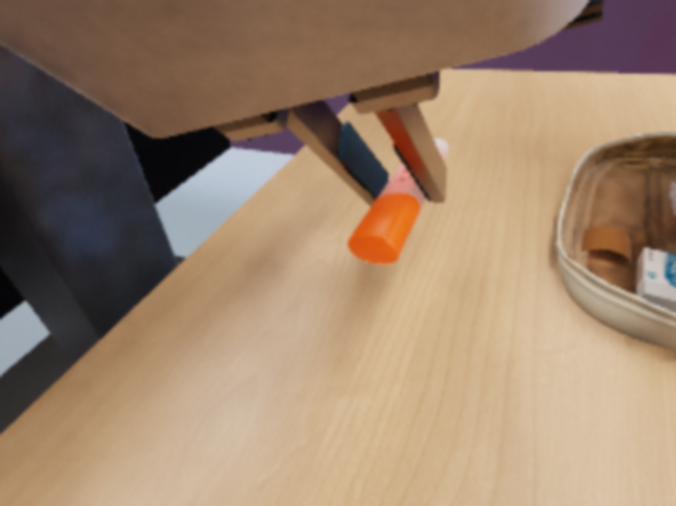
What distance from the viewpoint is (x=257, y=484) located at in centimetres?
16.9

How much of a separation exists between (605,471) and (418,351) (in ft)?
0.289

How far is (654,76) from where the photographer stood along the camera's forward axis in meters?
0.524

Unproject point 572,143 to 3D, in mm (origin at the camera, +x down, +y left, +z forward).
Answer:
(-103, -218, 395)

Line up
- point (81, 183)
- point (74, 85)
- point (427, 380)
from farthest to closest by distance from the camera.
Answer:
point (81, 183) → point (427, 380) → point (74, 85)

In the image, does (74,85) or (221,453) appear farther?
(221,453)

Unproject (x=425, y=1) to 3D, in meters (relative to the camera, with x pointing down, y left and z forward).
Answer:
(-0.053, -0.018, 0.087)

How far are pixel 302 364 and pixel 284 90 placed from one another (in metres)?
0.142

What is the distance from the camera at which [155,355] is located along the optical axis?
22.4cm

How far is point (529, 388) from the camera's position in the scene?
7.81 inches

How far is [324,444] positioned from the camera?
181 mm

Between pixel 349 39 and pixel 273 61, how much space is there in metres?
0.023

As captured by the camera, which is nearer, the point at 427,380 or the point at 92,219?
the point at 427,380

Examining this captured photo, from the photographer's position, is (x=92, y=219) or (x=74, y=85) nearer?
(x=74, y=85)

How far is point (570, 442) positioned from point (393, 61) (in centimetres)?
17.0

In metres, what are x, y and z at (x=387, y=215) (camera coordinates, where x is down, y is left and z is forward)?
(-0.017, -0.021, 0.184)

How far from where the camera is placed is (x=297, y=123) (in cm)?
15.9

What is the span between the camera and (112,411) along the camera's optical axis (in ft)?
0.649

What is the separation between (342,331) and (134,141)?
153.9 cm

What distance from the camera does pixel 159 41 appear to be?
106 millimetres

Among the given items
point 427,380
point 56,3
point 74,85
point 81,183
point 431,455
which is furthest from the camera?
point 81,183

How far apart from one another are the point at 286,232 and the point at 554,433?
205 millimetres

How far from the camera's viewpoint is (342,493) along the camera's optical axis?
16.5 cm
